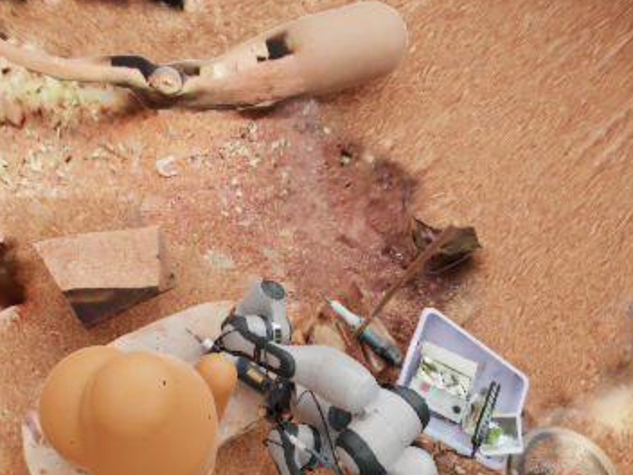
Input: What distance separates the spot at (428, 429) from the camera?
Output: 5.4 feet.
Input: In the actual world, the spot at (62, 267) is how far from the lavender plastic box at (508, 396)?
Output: 4.6 feet.
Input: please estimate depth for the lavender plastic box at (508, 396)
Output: 6.0 feet.
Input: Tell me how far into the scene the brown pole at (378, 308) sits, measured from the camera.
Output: 6.0 feet.
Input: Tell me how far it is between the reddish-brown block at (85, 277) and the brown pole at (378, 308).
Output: 3.1 feet.
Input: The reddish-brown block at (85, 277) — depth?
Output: 6.3 feet.
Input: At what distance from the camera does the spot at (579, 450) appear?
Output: 7.0 feet.
